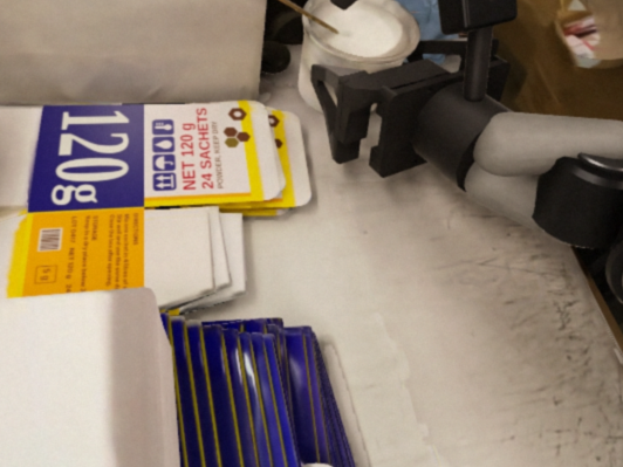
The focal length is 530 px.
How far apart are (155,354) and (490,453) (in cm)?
24.4

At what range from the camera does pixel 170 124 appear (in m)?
0.389

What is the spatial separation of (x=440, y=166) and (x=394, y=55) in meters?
0.099

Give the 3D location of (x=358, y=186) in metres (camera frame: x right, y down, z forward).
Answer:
(0.037, -0.036, 0.411)

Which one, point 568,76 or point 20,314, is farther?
point 568,76

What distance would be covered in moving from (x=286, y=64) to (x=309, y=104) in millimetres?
48

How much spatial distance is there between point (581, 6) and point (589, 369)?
57.67 inches

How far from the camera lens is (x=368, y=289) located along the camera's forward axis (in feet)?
1.187

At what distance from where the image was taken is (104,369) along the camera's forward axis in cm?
13.8

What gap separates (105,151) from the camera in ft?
1.203

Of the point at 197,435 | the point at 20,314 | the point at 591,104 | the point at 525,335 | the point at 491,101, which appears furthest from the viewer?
the point at 591,104

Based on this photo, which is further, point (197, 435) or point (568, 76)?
point (568, 76)

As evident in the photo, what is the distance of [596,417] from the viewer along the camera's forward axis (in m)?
0.336

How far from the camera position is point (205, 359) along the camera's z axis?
0.216 metres

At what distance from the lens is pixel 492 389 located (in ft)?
1.101

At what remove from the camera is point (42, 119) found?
1.227 feet

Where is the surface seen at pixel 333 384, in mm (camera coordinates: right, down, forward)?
(13, 91, 322)

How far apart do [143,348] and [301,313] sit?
0.207m

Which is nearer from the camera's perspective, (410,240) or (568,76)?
(410,240)

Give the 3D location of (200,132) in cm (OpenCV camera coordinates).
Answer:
(-8.2, -7.4, 38.9)

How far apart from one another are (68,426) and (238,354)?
102mm

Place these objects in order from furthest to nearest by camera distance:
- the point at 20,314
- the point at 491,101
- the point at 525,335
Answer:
the point at 525,335 → the point at 491,101 → the point at 20,314

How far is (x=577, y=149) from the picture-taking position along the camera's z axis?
292mm
